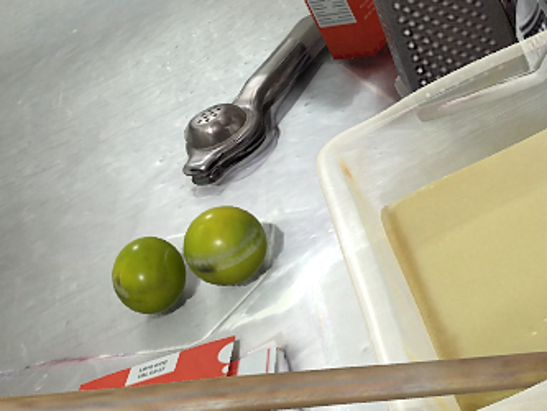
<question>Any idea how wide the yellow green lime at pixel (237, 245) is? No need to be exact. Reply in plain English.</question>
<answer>The estimated width of the yellow green lime at pixel (237, 245) is 5 centimetres.</answer>
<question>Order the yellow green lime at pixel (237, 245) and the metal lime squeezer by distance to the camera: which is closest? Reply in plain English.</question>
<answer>Of the yellow green lime at pixel (237, 245) and the metal lime squeezer, nearest the camera position is the yellow green lime.</answer>
